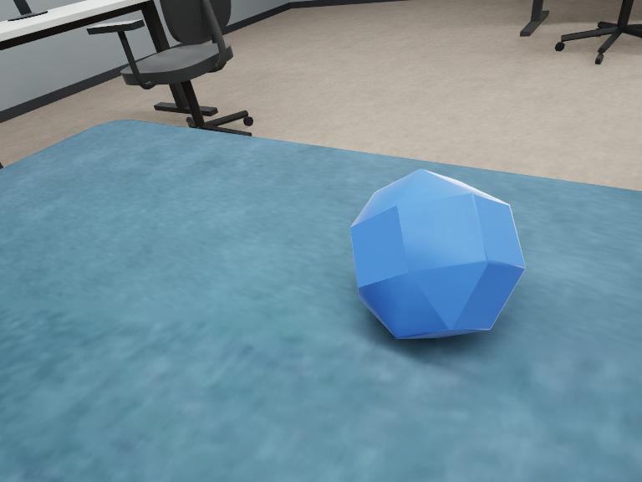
Does the camera see the blue faceted ball at (463, 254) from a shorter distance than pixel (221, 423)?
[a] Yes [b] No
Answer: a
So how far away from us is pixel (627, 376) in this picture?
[a] 15.6 cm [b] 7.1 cm [c] 10.5 cm
Answer: a
From the camera, how far is pixel (531, 425)?
[a] 14.7 cm [b] 26.8 cm [c] 8.1 cm
Answer: a
